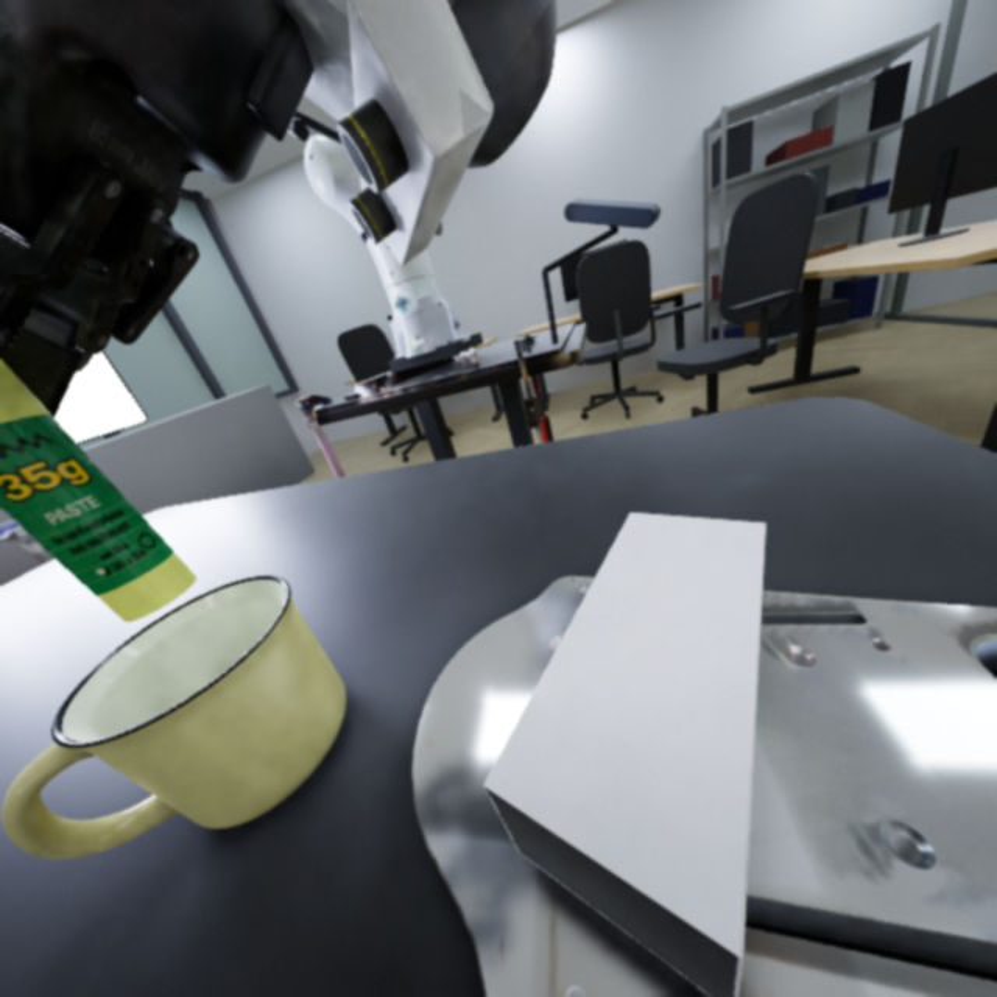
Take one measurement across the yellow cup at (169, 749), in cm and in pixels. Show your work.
True size: about 10.0 cm
Edges: (115, 649), (213, 828)
Apparent size = sqrt((213 - 115)^2 + (828 - 649)^2) = 204 px
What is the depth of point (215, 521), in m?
0.635
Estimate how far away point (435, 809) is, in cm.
14.6
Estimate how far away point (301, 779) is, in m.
0.182
